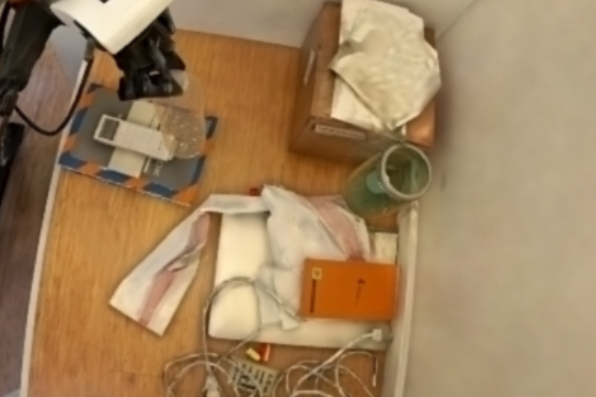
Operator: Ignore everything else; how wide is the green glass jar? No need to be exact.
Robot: approx. 4 inches
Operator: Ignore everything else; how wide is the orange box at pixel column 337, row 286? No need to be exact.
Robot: approx. 4 inches
